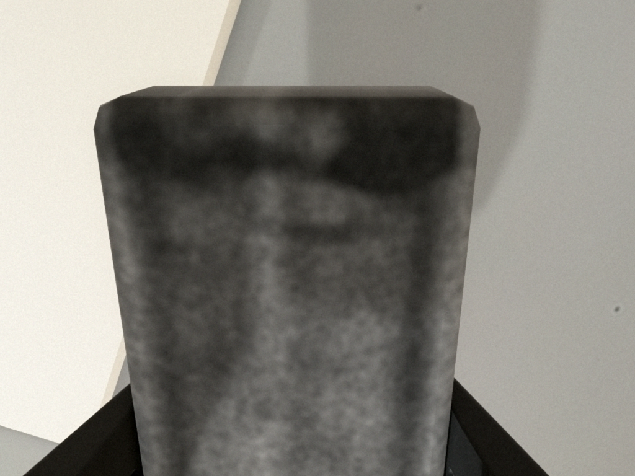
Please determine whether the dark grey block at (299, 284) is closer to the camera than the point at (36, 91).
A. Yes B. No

A. Yes

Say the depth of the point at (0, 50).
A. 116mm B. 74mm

A. 116mm

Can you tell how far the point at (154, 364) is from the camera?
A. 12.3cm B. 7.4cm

B. 7.4cm

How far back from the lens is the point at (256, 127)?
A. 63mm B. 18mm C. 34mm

A. 63mm

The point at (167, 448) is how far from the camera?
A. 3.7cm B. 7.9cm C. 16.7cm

B. 7.9cm

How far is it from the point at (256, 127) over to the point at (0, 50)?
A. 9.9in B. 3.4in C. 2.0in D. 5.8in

B. 3.4in

